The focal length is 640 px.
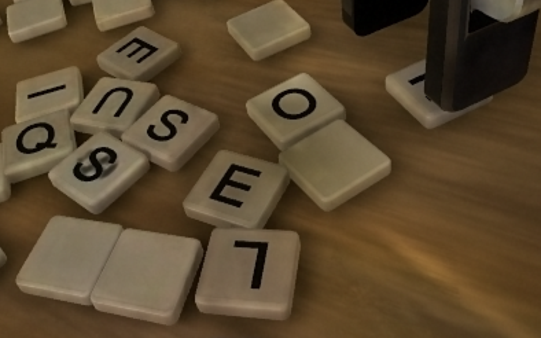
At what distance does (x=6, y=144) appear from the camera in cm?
16.6

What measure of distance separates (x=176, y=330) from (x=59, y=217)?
1.58 inches

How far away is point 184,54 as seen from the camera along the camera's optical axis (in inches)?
7.51

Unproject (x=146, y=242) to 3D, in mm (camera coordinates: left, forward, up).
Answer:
(27, 138, -16)

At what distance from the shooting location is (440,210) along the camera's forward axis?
14.1cm

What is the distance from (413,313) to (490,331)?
1.4 cm

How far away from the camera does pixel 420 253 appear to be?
134 mm

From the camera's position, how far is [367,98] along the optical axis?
167mm

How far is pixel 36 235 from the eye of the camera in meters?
0.151

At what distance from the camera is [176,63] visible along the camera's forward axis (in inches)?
7.41

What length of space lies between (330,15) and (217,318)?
10.3 centimetres

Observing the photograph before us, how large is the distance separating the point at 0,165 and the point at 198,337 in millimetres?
73

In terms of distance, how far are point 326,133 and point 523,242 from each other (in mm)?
48

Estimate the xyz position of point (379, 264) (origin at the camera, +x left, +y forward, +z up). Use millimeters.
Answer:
(-22, 134, -19)

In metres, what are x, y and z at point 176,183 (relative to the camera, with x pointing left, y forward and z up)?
(0.023, 0.156, -0.003)

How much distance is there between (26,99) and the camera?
17.8cm

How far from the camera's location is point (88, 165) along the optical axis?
0.156 m

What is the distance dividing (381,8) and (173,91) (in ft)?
0.199
